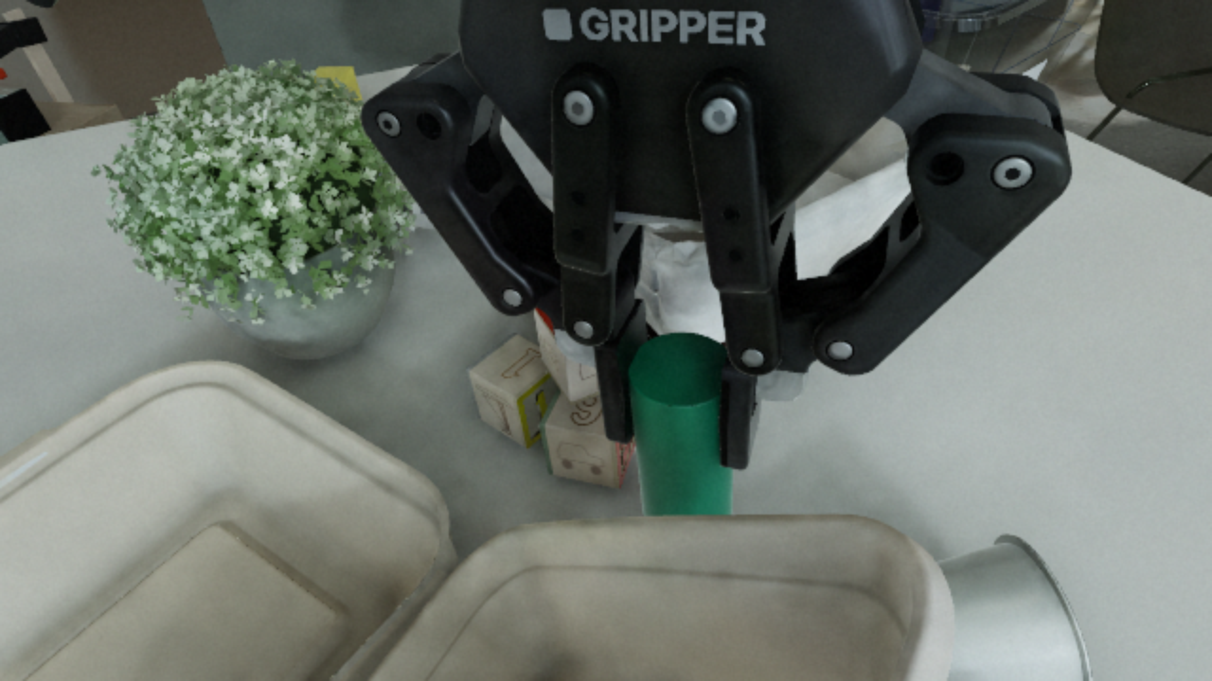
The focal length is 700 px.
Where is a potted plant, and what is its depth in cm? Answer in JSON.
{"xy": [302, 190], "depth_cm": 28.3}
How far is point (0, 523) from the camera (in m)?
0.235
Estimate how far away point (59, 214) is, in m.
0.474
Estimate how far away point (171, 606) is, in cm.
24.2
